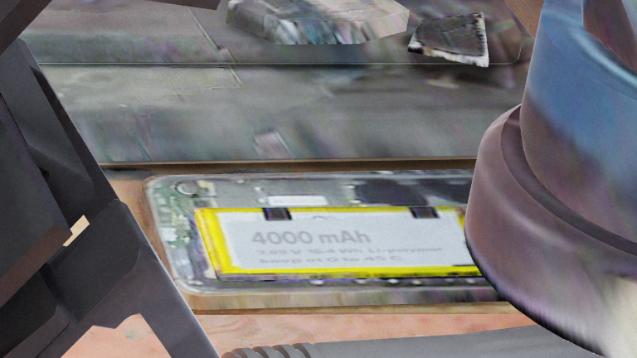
Of the two, point [2, 298] and the dark grey flat fragment @ [471, 31], the one nearest the camera is point [2, 298].
Along the camera's viewing axis, point [65, 70] is 73.2 cm out.
From the lens, point [369, 95] is about 75.0 cm away.
From the look of it, point [429, 181] is 73.3 cm from the camera.
From the look of it, point [529, 225] is 41.3 cm from the camera.
